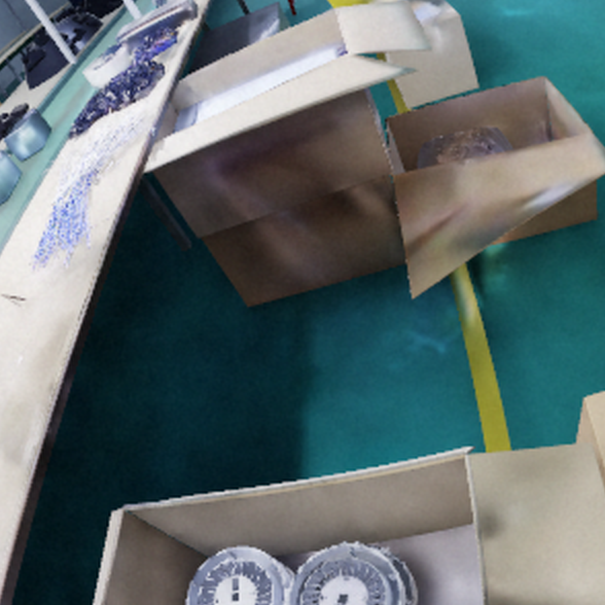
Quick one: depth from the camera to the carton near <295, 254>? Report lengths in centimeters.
It's 148.9 centimeters away.
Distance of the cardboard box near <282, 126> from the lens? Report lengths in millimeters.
The cardboard box near <282, 126> sits about 1166 millimeters away.
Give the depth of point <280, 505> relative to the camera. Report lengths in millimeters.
623 millimeters, roughly.
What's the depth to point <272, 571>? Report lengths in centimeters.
71.5 centimeters.
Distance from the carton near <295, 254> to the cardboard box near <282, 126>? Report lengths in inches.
Roughly 16.5 inches.
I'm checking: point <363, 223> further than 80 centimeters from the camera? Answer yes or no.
Yes
